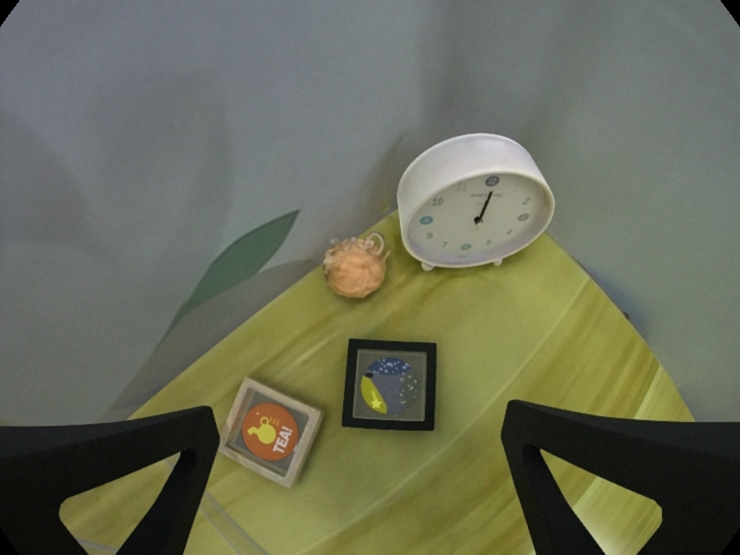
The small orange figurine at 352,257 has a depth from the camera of 23.5 centimetres.
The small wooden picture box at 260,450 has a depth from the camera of 20.1 centimetres.
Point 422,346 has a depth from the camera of 22.6 centimetres.
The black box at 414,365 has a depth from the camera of 22.8 centimetres.
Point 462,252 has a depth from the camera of 26.7 centimetres.
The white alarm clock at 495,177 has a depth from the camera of 18.3 centimetres.
